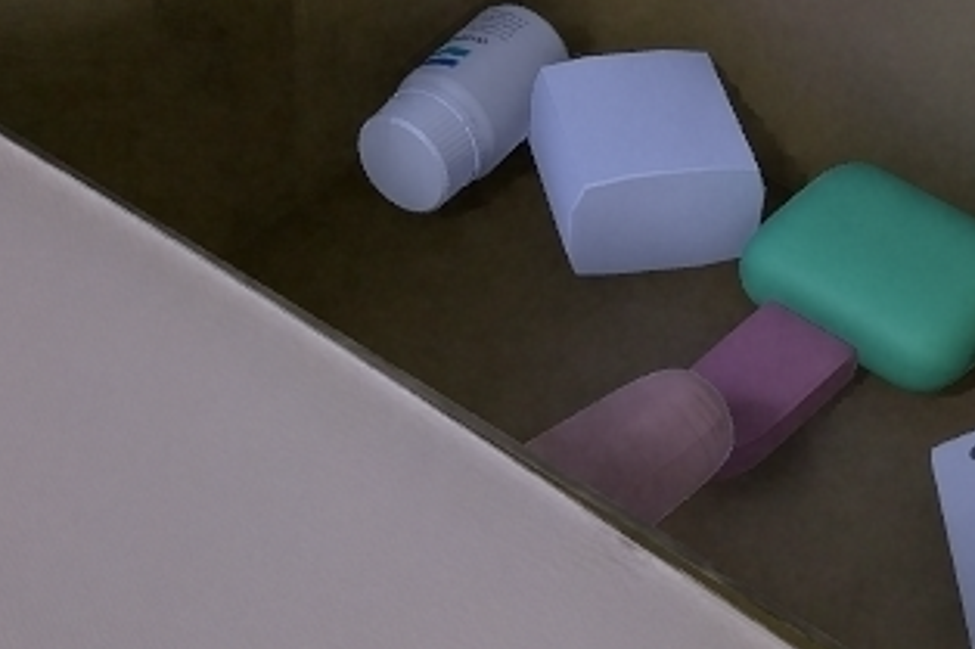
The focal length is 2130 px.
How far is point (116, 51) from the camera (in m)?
0.388
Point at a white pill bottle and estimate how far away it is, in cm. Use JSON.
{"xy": [479, 79], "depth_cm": 45.5}
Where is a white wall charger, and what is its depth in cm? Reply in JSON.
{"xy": [672, 190], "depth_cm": 44.0}
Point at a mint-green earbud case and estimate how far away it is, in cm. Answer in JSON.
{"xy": [917, 324], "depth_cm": 42.1}
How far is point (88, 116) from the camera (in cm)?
39.3
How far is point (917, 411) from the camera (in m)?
0.431
